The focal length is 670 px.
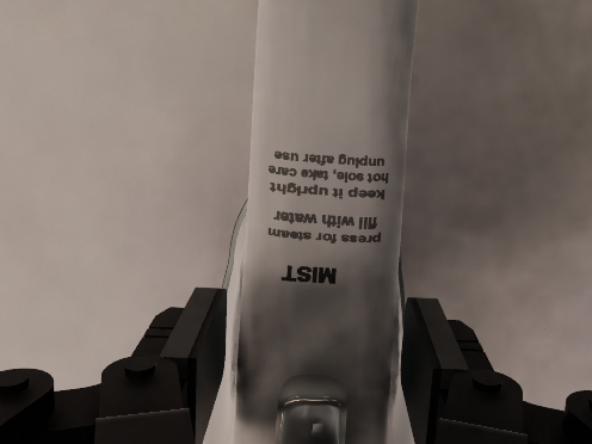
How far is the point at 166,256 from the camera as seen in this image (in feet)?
0.824

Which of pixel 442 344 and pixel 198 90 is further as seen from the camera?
pixel 198 90

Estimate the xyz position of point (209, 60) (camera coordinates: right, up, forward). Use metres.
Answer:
(-0.030, 0.056, 0.232)

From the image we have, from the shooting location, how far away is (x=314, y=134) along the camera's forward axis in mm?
115

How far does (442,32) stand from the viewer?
0.229 m

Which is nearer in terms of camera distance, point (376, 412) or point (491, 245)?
point (376, 412)

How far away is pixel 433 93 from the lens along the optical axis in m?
0.234

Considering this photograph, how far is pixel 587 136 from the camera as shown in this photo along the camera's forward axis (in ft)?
0.768

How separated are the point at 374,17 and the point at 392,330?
0.201 ft

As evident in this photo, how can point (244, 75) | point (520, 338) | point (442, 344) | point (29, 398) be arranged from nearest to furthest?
point (29, 398) < point (442, 344) < point (244, 75) < point (520, 338)

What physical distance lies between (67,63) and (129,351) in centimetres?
10.7

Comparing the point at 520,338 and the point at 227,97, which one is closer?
the point at 227,97

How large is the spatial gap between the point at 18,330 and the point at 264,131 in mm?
181

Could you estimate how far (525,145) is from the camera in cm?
23.7

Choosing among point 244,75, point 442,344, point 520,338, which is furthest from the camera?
point 520,338

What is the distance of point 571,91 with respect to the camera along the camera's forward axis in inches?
9.11

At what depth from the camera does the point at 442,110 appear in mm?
235

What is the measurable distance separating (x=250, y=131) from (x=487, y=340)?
0.119m

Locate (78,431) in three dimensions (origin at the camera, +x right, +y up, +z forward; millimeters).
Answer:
(-33, -32, 109)

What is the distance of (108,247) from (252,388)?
0.432ft

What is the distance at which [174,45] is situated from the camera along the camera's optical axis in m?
0.231

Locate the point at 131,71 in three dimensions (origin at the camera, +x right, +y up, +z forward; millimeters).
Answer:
(-56, 52, 234)
